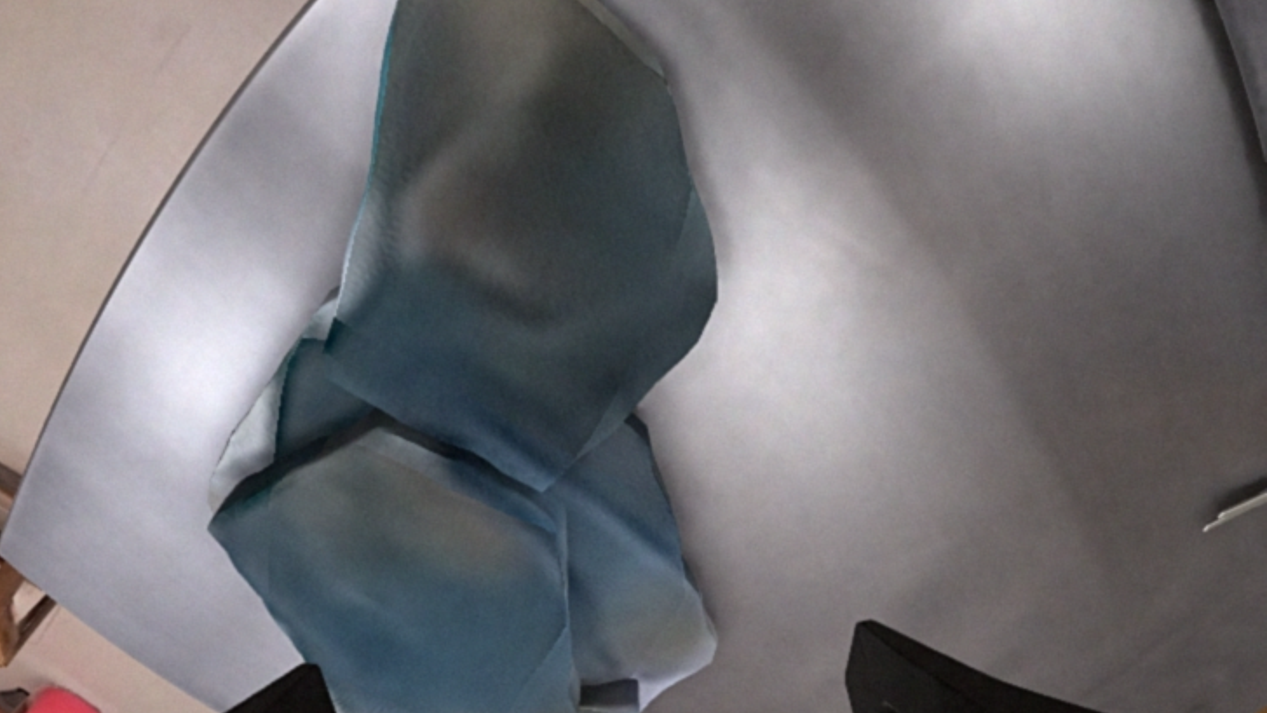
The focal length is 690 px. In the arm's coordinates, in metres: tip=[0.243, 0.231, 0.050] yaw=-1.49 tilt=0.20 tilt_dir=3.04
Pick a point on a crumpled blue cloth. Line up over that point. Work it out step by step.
Crumpled blue cloth: at (487, 394)
Spot straight below the gripper: (587, 436)
Offset right in the image ≈ -0.023 m
Offset up in the image ≈ 0.011 m
Image right, in the arm's axes = (cos(yaw), sin(yaw)) = (cos(-1.49), sin(-1.49)) = (0.081, -0.997)
Image up, in the arm's axes = (-sin(yaw), cos(yaw)) = (0.997, 0.081)
Move = offset right * image right + offset up * image up = -0.023 * (0.081, -0.997) + 0.011 * (0.997, 0.081) = (0.009, 0.024) m
Target = tip + move = (0.243, 0.231) + (0.009, 0.024) = (0.252, 0.255) m
Distance to move = sqrt(0.009^2 + 0.024^2) = 0.026 m
Lined up already (within 0.02 m)? 0.026 >= 0.02, so no
